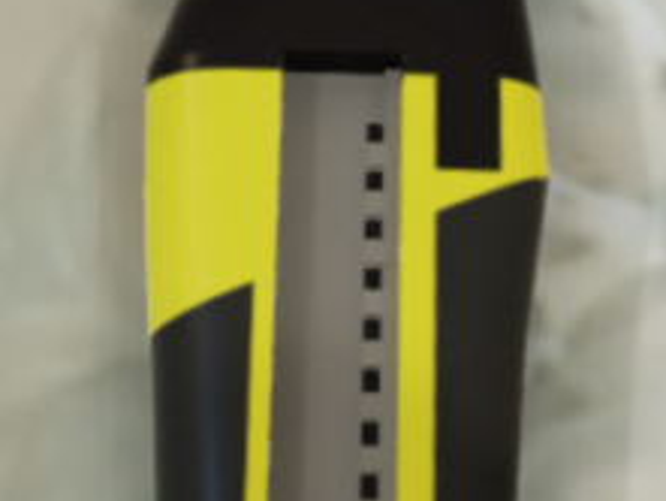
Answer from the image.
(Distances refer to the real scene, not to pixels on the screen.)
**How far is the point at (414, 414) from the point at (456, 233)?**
0.6 inches

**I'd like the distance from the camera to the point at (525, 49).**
5.7 inches

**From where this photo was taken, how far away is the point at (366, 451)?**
5.3 inches

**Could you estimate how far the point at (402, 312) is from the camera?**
5.3 inches

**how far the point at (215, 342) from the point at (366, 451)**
0.6 inches

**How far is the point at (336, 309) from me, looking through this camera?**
5.5 inches

